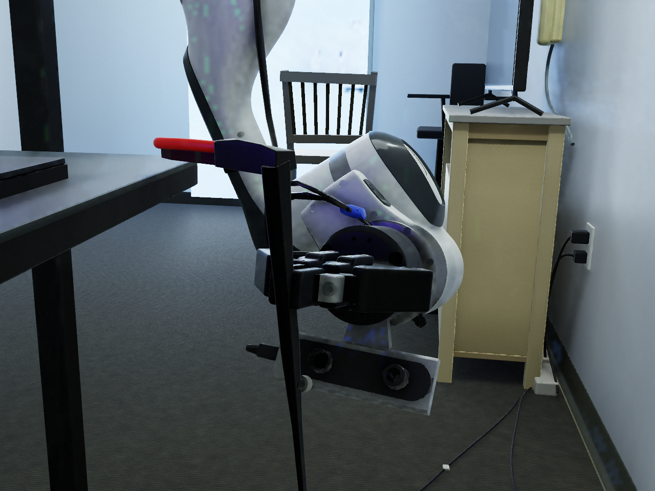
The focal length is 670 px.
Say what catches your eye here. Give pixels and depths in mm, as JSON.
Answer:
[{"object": "clamp", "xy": [261, 160], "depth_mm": 351}]

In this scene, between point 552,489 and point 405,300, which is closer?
point 405,300

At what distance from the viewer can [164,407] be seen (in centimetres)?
176.5

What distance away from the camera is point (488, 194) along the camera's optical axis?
5.950ft

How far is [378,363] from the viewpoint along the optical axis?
529 mm

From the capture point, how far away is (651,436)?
4.064 ft

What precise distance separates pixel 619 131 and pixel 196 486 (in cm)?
123.2

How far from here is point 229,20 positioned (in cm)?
59.0

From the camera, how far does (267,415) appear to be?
1.733 m

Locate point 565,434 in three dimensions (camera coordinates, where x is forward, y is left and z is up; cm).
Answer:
(166.7, -58.9, -47.0)

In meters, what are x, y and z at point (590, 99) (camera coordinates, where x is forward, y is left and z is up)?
(1.854, -0.724, 0.401)

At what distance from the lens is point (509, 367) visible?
206.3cm

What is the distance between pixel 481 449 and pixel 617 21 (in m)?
1.076

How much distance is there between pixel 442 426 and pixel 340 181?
127.5cm

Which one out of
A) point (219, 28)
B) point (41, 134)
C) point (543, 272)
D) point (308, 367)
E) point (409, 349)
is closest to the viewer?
point (308, 367)

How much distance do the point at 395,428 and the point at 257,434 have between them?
342 mm

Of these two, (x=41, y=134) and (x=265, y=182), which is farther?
(x=41, y=134)

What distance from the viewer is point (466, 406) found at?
1.803 meters
